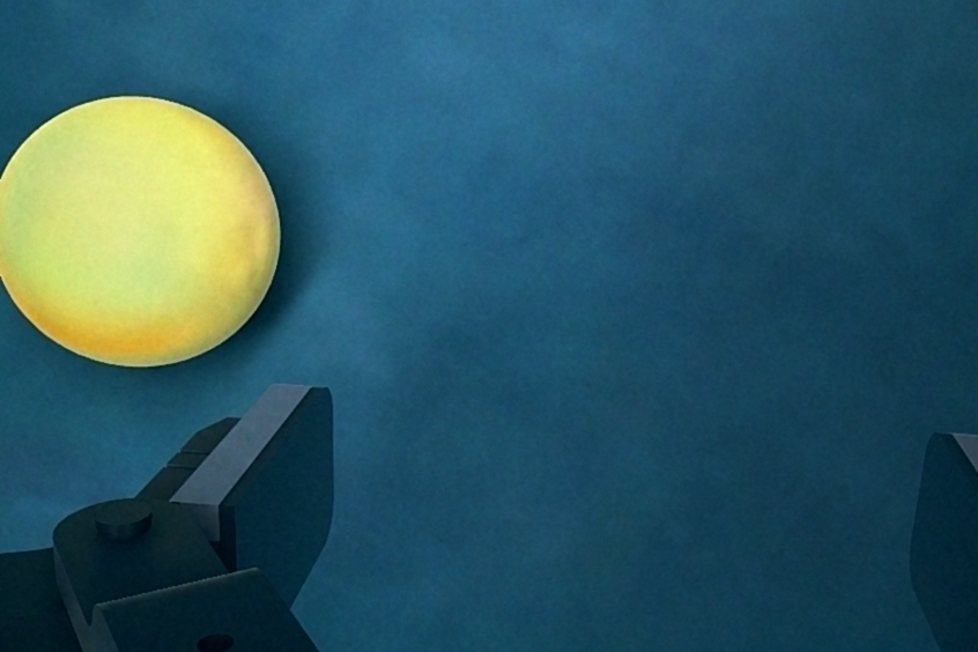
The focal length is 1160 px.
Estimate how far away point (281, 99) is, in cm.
24.8
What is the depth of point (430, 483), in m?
0.242
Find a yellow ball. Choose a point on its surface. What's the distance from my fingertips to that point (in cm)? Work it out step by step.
Where the fingertips would meet: pixel (624, 467), depth ~ 15.4 cm
Yellow ball: pixel (179, 214), depth ~ 20.0 cm
Forward = object depth - fingertip depth = 20.0 - 15.4 = 4.6 cm
Right of the fingertips ~ -7.6 cm
Down from the fingertips ~ -3.8 cm
Straight-line distance = sqrt(forward**2 + right**2 + down**2) = sqrt(4.6**2 + (-7.6)**2 + (-3.8)**2) = 9.7 cm
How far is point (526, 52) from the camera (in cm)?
25.0
